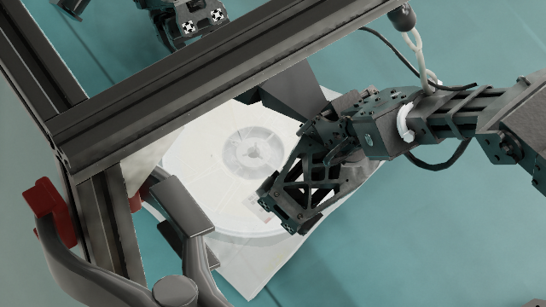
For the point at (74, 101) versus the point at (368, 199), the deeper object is the point at (368, 199).
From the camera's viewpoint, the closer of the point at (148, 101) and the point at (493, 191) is the point at (148, 101).
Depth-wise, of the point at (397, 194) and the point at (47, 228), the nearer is the point at (47, 228).
